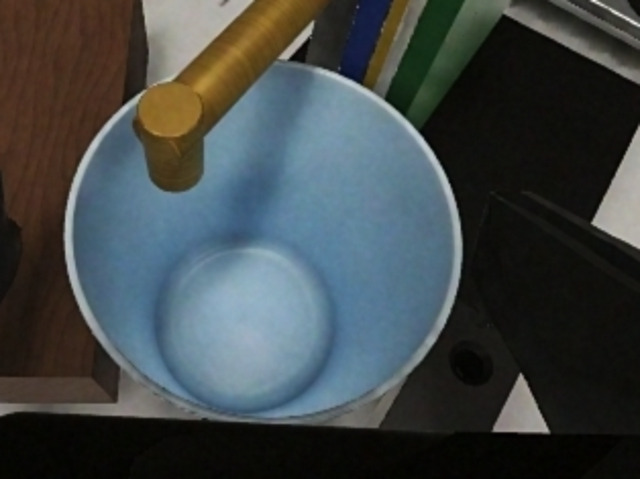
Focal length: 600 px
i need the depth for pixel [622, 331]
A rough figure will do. ~9 centimeters
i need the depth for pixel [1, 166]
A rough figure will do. ~15 centimeters
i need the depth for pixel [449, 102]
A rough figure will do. ~23 centimeters
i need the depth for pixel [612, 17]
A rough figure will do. ~24 centimeters
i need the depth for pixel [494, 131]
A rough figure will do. ~23 centimeters
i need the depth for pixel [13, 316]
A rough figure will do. ~14 centimeters
